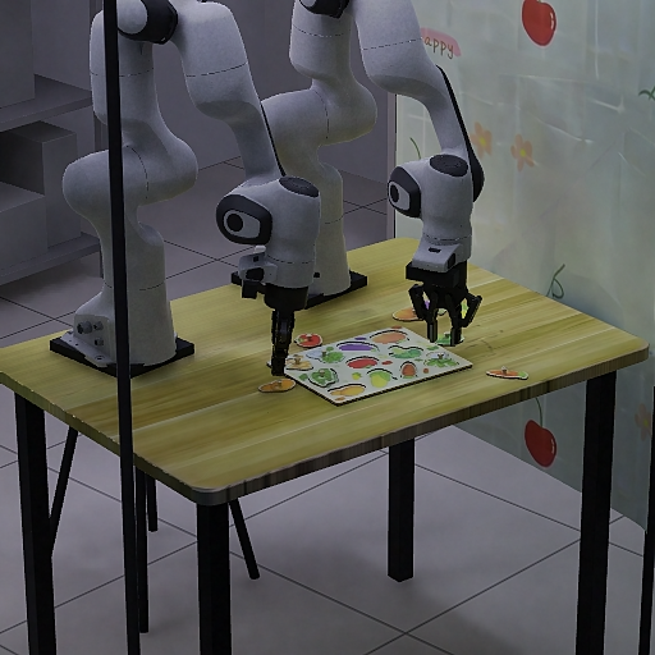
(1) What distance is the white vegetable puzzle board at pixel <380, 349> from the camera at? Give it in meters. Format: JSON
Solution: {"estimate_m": 4.53}
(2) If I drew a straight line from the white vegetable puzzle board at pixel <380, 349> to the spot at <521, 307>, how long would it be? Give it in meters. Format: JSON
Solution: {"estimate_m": 0.35}
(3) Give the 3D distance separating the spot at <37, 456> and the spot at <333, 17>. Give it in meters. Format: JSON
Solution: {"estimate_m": 0.97}
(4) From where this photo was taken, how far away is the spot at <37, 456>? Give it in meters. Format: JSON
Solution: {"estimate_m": 4.58}
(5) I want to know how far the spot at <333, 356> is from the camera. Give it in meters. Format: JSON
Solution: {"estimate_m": 4.50}
